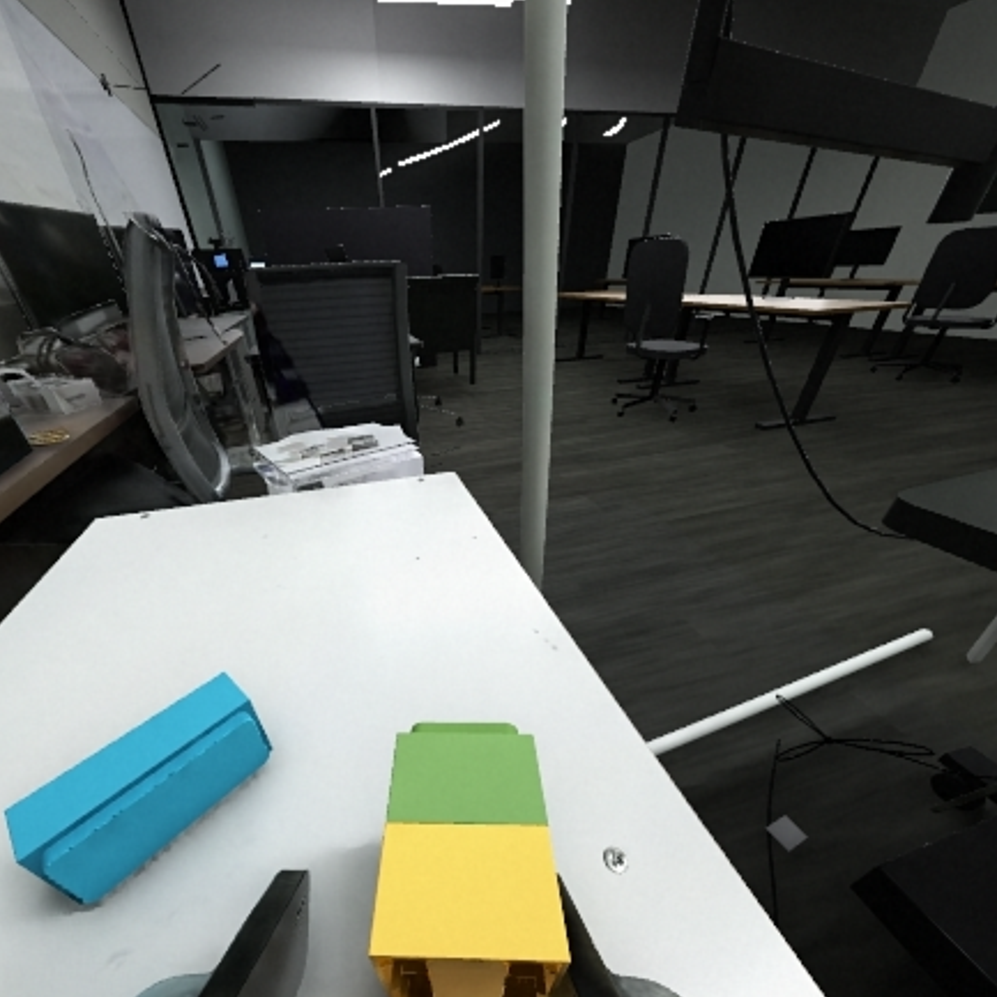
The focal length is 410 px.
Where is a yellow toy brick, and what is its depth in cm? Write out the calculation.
Location: (431, 945)
Edge pixels: (373, 926), (566, 929)
Apparent span = √((566 − 373)² + (929 − 926)²) = 193 px
True span ≈ 3.1 cm
Depth = focal length × true span ÷ apparent span = 410 × 3.1 ÷ 193 = 6.6 cm
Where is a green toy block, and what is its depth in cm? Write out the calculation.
Location: (473, 777)
Edge pixels: (391, 772), (541, 775)
Apparent span = √((541 − 391)² + (775 − 772)²) = 150 px
True span ≈ 3.2 cm
Depth = focal length × true span ÷ apparent span = 410 × 3.2 ÷ 150 = 8.7 cm
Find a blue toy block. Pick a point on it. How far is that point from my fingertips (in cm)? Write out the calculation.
Where the fingertips would meet: pixel (418, 901), depth ≈ 9.9 cm
Blue toy block: pixel (118, 784), depth ≈ 12.1 cm
Ahead = object depth − fingertip depth = 12.1 − 9.9 = 2.2 cm
Right of the fingertips ≈ -8.9 cm
Down from the fingertips ≈ -1.6 cm
Straight-line distance = √(ahead² + right² + down²) = √(2.2² + (-8.9)² + (-1.6)²) = 9.3 cm
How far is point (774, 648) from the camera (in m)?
1.274
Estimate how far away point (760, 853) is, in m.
0.837
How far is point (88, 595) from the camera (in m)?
0.248
